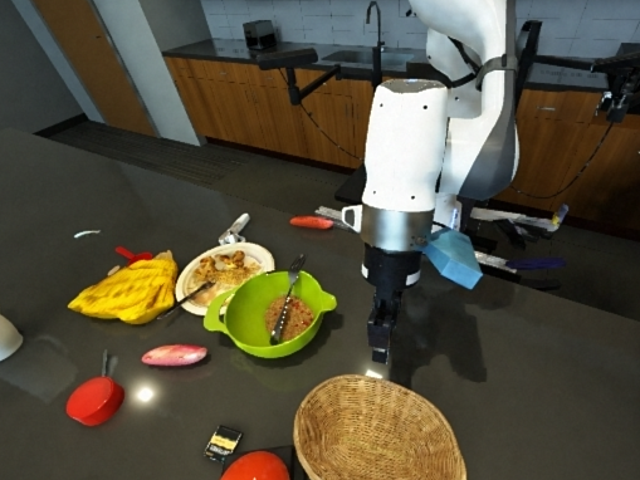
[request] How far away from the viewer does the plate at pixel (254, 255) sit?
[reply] 82.4 centimetres
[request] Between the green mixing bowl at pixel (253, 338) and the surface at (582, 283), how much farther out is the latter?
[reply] 98.3 centimetres
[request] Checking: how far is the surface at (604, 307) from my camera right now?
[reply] 147.4 centimetres
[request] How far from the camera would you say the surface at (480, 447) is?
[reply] 42.5 centimetres
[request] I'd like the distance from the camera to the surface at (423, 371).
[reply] 52.9 centimetres
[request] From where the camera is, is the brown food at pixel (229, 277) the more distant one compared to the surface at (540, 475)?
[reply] yes
